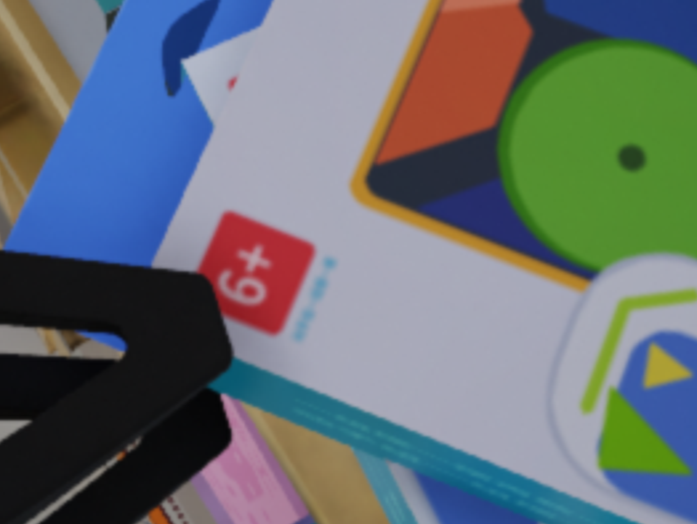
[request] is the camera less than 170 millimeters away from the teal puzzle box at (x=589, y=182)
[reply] No
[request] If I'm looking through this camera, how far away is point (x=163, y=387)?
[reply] That's 284 millimeters.
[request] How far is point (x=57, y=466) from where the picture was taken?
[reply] Close to 276 millimeters.
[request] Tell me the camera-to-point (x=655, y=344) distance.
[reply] Somewhere near 314 millimeters.
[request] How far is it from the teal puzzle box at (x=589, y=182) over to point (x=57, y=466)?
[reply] It comes to 101 millimeters.
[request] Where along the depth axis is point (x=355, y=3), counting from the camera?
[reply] It's 329 millimeters away.
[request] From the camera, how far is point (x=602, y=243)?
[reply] I'd estimate 318 millimeters.
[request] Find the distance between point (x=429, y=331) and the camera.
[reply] Looks like 312 millimeters.
